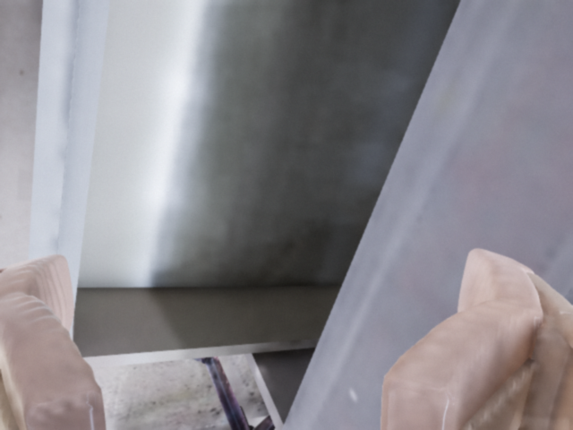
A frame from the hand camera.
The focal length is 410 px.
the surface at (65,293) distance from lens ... 12.2 cm
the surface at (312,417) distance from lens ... 35.4 cm
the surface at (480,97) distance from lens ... 23.3 cm
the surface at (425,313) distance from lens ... 25.5 cm
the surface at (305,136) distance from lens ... 50.4 cm
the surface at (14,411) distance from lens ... 6.2 cm
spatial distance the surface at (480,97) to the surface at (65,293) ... 22.6 cm
